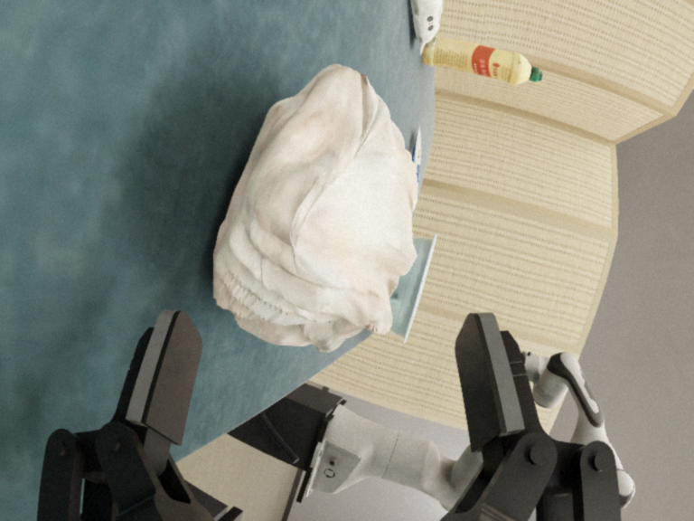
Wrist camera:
Input: Is it more than 100 cm from the camera to the yellow bottle at <464, 52>?
Output: no
Input: How far from the camera would you say the white wipes pack at <431, 11> is, in centimeters? Answer in a sentence.
Output: Measured from the camera, the white wipes pack at <431, 11> is 36 cm away.
Input: Find the depth of the surface at <362, 349>. [centimeters] Answer in a sentence.
Output: The surface at <362, 349> sits 155 cm from the camera.
